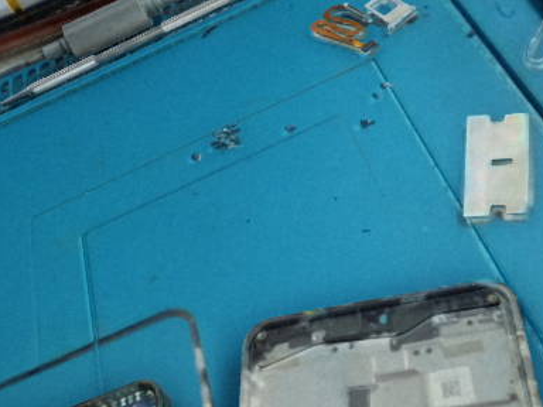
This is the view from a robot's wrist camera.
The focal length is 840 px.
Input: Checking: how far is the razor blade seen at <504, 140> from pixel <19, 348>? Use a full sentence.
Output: The segment joining the razor blade seen at <504, 140> and pixel <19, 348> has a length of 6.7 inches.
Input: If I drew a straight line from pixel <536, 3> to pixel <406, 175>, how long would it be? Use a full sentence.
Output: A straight line from pixel <536, 3> to pixel <406, 175> would be 3.4 inches long.
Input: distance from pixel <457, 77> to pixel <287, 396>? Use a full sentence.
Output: Measured point to point, pixel <457, 77> and pixel <287, 396> are 5.0 inches apart.
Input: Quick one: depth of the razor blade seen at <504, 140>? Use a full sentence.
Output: The razor blade seen at <504, 140> sits 10.2 inches from the camera.
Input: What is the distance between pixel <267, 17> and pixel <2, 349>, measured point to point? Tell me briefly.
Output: distance from pixel <267, 17> to pixel <2, 349> is roughly 6.5 inches
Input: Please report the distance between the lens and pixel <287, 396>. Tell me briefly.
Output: From the lens, pixel <287, 396> is about 8.9 inches away.
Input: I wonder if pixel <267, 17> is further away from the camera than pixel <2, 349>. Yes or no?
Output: Yes.
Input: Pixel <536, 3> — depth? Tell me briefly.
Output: Pixel <536, 3> appears at a camera distance of 11.6 inches.
